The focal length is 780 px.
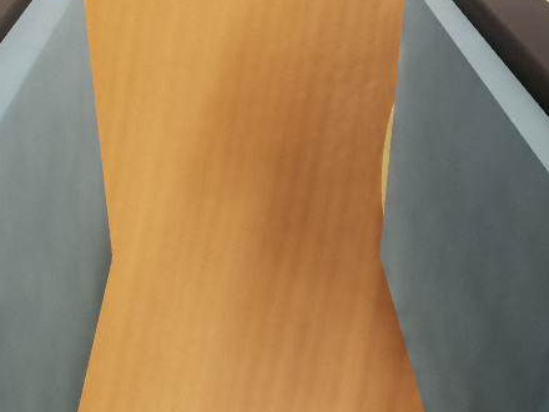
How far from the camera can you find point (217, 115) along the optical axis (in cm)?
17.2

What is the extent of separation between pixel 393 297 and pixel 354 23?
0.117 meters

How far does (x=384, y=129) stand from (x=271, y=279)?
0.043m

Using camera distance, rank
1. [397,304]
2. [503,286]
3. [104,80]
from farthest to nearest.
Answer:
[104,80] > [397,304] > [503,286]

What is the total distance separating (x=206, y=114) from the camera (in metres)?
0.171

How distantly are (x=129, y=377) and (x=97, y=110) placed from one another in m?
0.059

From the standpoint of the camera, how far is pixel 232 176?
173mm

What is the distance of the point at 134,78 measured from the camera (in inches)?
6.60

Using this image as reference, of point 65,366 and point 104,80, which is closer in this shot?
point 65,366

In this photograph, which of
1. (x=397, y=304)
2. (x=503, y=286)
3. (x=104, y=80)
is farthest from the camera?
(x=104, y=80)

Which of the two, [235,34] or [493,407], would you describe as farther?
[235,34]

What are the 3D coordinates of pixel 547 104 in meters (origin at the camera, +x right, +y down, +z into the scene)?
(0.014, -0.005, 0.043)

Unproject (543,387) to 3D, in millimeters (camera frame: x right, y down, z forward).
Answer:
(12, 8, 38)

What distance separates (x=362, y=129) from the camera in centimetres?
18.0

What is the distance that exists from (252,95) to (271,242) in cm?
3.3

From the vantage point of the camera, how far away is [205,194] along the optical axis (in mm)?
172

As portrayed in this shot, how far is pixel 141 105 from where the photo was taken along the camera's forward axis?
16.8 cm

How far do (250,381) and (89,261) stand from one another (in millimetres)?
115

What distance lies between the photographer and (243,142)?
173 millimetres

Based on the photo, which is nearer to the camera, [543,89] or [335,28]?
[543,89]

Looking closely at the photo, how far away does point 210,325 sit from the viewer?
0.172 m

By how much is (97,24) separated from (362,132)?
0.211 ft

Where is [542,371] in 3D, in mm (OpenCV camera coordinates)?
(12, 8, 38)
